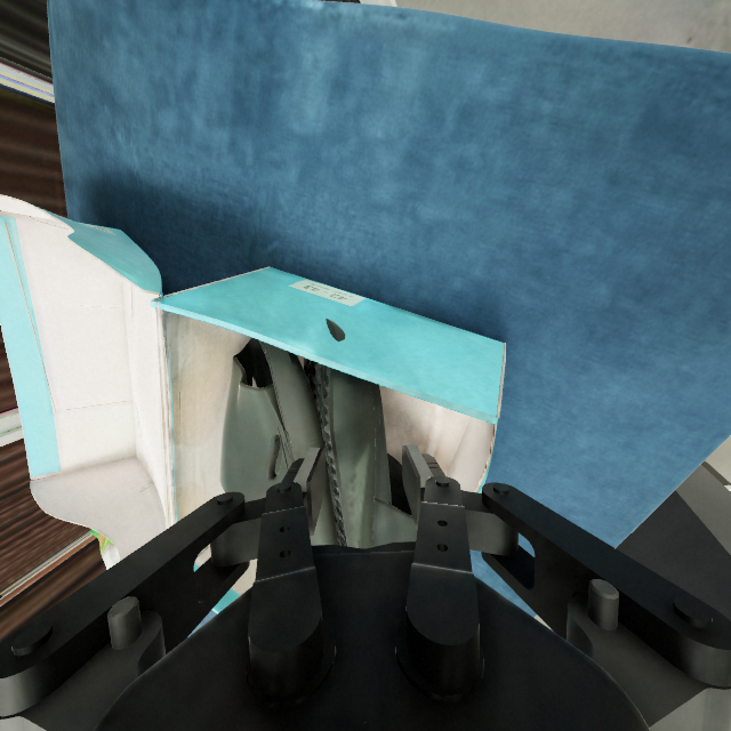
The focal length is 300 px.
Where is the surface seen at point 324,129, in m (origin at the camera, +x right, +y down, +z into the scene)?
(-0.028, -0.161, 0.205)

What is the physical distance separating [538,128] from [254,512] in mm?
237

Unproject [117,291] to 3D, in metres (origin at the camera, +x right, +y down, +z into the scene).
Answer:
(-0.259, -0.077, 0.313)

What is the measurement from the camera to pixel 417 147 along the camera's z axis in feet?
0.625

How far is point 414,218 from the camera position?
20.4 centimetres

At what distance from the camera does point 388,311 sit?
215mm

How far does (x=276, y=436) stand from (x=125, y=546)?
25.3 cm

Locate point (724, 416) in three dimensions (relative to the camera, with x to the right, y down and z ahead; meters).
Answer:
(0.217, 0.031, 0.182)

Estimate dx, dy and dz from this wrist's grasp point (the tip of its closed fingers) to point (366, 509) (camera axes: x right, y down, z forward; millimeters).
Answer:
(1, 36, 33)

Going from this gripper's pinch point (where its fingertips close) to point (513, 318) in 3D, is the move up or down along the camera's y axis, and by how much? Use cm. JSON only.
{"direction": "up", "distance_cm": 8.3}

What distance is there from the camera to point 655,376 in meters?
0.187

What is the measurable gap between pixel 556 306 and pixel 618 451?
0.112m

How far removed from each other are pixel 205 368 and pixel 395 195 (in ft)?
0.601

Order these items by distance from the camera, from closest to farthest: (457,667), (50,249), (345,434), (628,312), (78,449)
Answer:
(457,667) → (345,434) → (628,312) → (50,249) → (78,449)

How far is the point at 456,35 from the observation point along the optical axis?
167mm

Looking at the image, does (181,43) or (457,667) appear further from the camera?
(181,43)

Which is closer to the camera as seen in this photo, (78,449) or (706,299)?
(706,299)

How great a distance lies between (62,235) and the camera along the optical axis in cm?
27.0

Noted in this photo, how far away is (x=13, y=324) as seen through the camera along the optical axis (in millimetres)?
277

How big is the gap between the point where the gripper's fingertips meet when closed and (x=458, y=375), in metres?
0.065

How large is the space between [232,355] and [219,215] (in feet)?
0.393

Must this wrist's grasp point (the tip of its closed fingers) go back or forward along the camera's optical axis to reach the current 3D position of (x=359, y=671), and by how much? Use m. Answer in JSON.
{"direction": "back", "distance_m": 0.097}

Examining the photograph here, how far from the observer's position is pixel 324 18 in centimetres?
18.5

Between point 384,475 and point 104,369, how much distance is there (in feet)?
1.134

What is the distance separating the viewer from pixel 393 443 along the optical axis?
0.264 metres

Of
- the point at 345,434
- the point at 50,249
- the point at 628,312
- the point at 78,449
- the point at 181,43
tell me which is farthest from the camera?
the point at 78,449

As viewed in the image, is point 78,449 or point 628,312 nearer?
point 628,312
